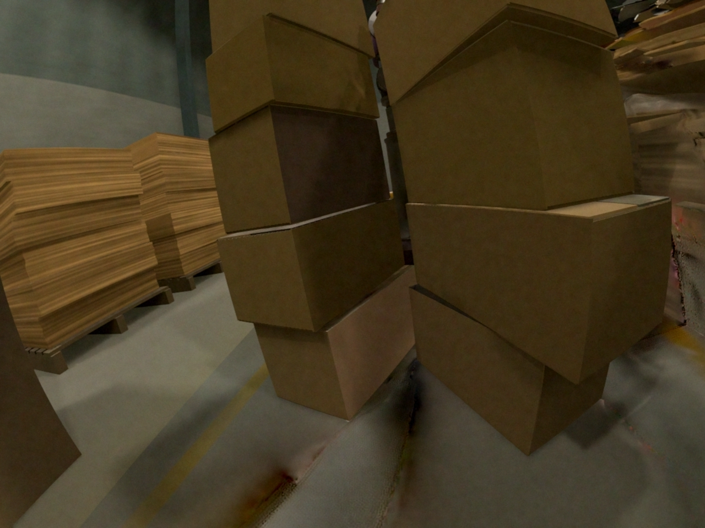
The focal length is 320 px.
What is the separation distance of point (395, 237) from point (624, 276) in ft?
2.394

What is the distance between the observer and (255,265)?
0.700 m

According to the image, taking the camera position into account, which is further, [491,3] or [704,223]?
[704,223]

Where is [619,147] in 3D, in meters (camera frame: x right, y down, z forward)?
(0.448, -0.197, 0.382)

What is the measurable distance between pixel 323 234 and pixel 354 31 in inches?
27.96

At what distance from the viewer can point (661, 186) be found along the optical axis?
27.66 inches

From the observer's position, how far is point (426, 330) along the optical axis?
0.840 meters

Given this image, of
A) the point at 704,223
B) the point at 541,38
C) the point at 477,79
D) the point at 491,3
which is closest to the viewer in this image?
the point at 491,3

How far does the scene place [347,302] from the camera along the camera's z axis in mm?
771

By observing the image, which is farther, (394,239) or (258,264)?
(394,239)

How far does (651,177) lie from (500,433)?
3.274ft

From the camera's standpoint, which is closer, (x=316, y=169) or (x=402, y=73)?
(x=402, y=73)

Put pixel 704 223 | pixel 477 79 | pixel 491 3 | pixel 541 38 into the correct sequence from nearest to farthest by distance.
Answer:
pixel 491 3
pixel 541 38
pixel 477 79
pixel 704 223

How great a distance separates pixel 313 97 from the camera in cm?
71.2

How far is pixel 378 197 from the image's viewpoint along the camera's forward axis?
3.290 ft

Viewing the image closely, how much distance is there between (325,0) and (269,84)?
42.1 cm

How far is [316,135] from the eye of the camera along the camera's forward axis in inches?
29.72

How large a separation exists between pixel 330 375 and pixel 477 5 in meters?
0.761

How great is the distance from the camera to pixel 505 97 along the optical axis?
37.4cm

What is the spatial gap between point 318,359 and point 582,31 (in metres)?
0.821

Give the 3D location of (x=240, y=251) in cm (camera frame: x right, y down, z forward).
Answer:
(-25.9, -3.0, 71.3)

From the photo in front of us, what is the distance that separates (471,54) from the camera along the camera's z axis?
408 mm

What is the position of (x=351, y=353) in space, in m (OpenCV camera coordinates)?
(-0.003, 0.212, 0.736)
